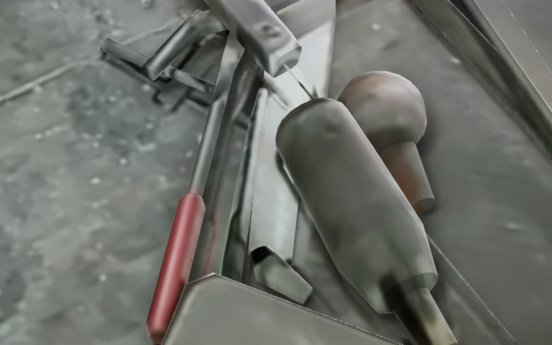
Query: How far apart are the red handled file at (168, 284) and pixel (400, 89) in real space, point to point?
Result: 8.9 centimetres.
Query: Find the depth of the red handled file at (168, 284).
Result: 46.9 centimetres.
Query: How far is pixel (425, 323) from where the picture was taken?
Result: 46.8 centimetres.
Query: Estimate the real-world distance between pixel (185, 240) and pixel (543, 0).
Result: 12.9 centimetres.
